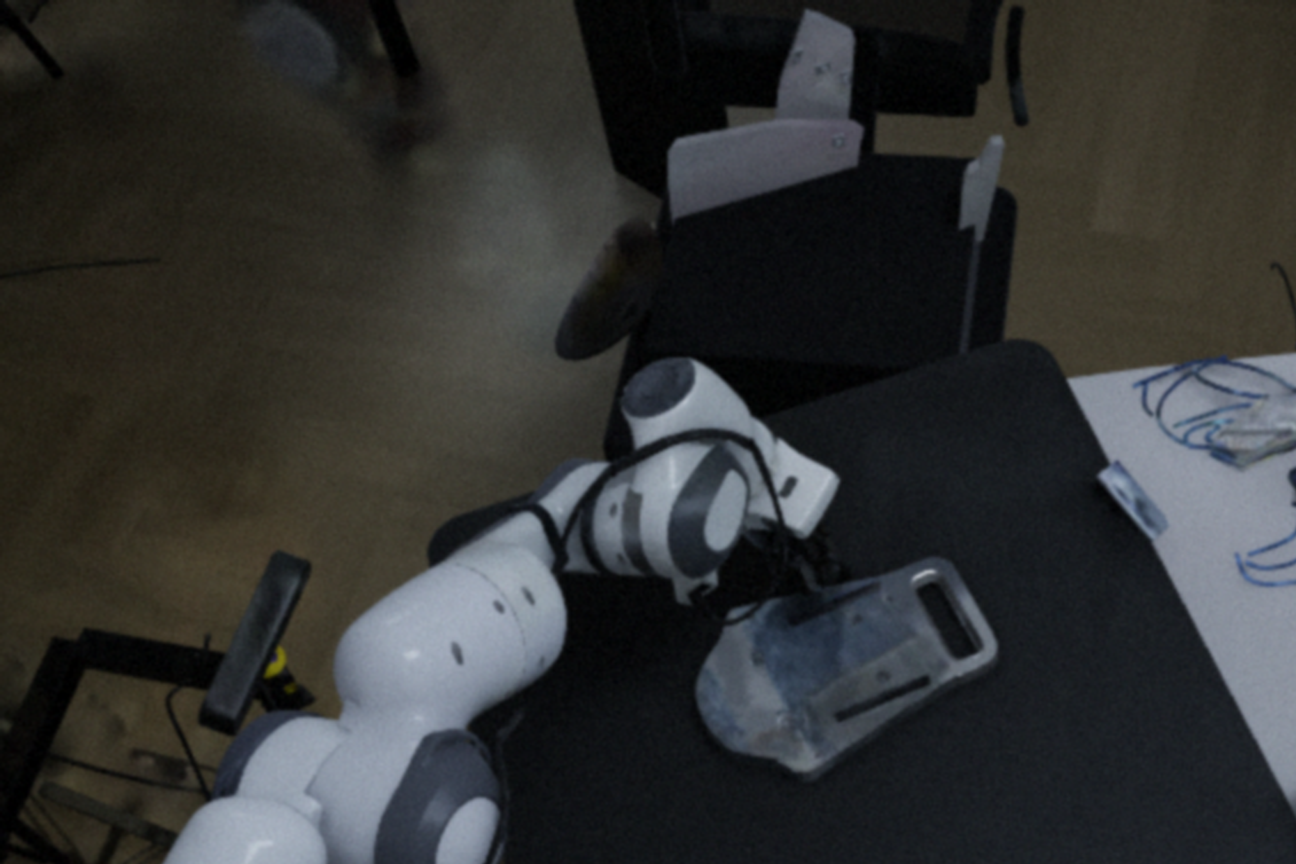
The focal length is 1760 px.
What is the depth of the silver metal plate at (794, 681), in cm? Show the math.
Real size ≈ 28.5 cm
Edge pixels: (711, 737), (965, 585)
Size in the image = sqrt((965 - 711)^2 + (737 - 585)^2) = 296 px
Distance = focal length * real size / size in the image = 1760 * 28.5 / 296 = 169.5 cm
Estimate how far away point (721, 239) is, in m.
2.154
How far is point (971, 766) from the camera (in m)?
1.618
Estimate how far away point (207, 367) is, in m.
2.934
